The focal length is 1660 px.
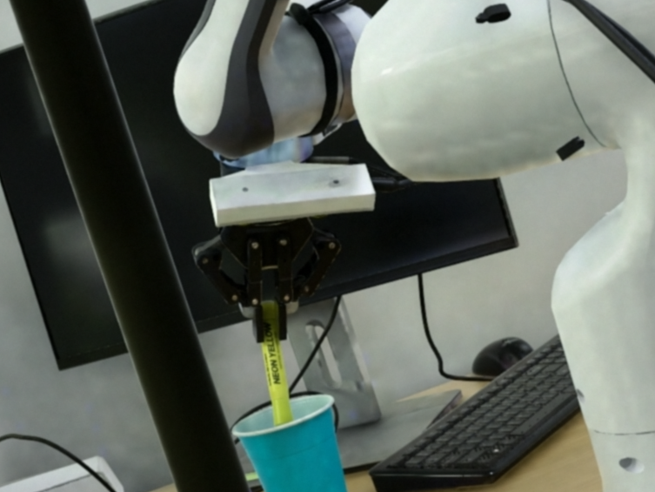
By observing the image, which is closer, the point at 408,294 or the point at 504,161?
the point at 504,161

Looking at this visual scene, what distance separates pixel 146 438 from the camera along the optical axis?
196.0 cm

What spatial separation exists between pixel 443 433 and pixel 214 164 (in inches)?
14.62

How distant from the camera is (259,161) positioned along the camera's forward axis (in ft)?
4.621

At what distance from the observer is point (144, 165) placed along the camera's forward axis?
1763mm

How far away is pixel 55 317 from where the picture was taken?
181.8 centimetres

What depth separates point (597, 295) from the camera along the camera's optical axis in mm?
833

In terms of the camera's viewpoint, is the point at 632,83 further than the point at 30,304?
No

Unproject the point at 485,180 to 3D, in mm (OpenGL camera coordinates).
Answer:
(158, 65, -1664)

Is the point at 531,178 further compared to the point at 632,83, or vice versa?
the point at 531,178

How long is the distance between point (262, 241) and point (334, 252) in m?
0.067

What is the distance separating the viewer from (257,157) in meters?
1.407

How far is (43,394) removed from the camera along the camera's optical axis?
1930 mm

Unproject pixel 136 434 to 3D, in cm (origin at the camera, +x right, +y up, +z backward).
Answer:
(-22.5, -22.2, -195.7)

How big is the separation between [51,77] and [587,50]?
0.288m

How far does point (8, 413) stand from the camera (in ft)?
6.307

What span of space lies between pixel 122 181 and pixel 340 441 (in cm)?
119.1

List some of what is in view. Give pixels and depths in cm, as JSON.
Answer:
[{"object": "black keyboard", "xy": [447, 455], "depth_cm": 155.8}, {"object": "blue cup", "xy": [310, 481], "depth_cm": 147.0}, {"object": "highlighter", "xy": [271, 367], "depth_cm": 151.1}]
